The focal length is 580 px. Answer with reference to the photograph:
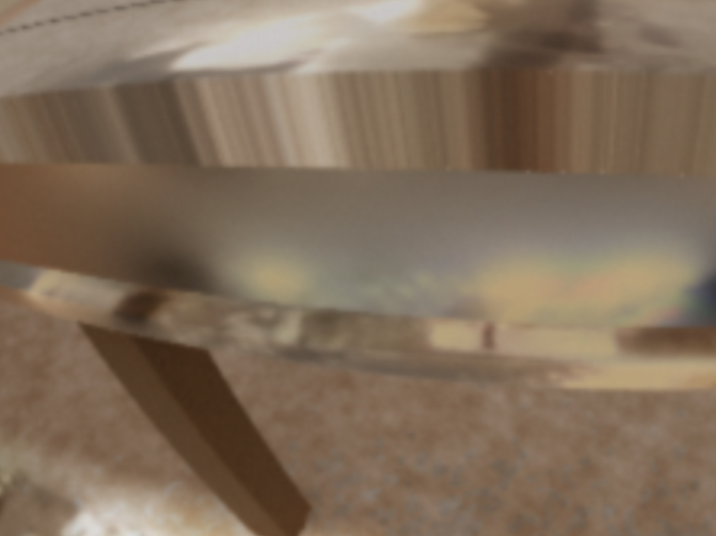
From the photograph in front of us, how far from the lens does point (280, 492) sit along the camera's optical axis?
2.408ft

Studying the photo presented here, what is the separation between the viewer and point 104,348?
50.6cm

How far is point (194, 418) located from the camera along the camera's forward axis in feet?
1.83

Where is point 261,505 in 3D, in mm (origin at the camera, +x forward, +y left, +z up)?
(684, 129, -294)

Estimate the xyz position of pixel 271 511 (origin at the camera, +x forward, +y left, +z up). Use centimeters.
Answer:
(70.7, 12.1, -31.2)

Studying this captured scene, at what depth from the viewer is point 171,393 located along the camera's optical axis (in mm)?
524

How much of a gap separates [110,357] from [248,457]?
22.0cm

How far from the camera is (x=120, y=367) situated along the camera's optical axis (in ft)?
1.71

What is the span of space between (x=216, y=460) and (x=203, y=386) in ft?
0.32

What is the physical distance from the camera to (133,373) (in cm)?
52.1

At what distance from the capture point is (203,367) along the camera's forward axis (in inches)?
22.57

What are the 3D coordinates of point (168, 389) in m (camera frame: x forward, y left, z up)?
(0.520, 0.178, -0.115)

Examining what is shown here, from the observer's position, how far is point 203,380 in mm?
574

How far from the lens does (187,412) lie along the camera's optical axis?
0.55 meters
